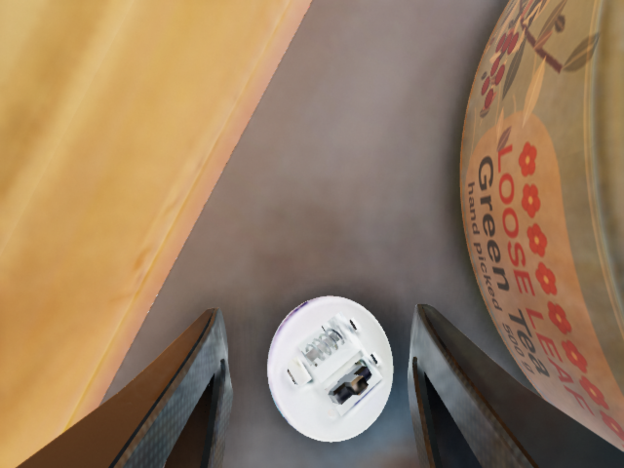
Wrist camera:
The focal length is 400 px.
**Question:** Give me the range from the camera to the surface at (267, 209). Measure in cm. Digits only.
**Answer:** 11.6

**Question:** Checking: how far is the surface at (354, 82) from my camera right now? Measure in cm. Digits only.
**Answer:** 11.6

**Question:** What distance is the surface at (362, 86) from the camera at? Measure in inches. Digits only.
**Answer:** 4.6

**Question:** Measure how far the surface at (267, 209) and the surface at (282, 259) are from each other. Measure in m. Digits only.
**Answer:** 0.015

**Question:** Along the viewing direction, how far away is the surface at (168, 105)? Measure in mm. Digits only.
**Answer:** 85

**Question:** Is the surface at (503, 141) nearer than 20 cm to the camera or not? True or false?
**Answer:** True.

